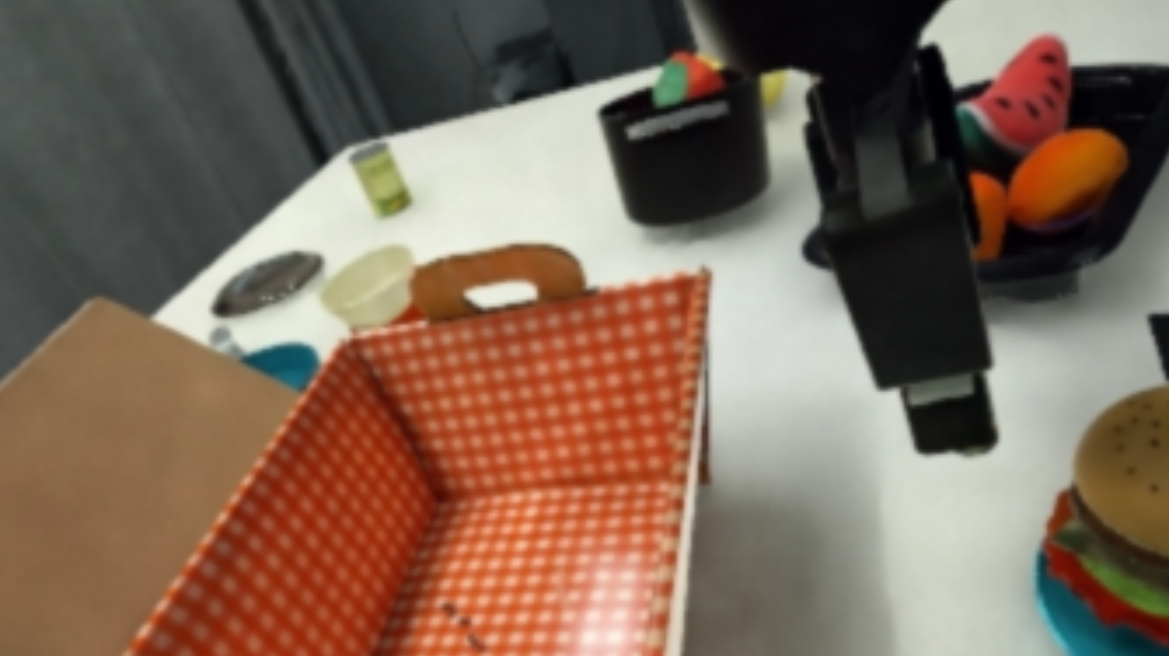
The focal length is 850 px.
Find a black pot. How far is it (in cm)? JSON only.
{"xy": [675, 148], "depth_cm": 55.7}
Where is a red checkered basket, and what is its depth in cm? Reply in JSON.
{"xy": [476, 472], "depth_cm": 42.5}
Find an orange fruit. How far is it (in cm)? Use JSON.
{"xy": [1083, 183], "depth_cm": 42.0}
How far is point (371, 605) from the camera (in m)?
0.376
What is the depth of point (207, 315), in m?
0.818
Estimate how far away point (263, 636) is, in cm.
31.9
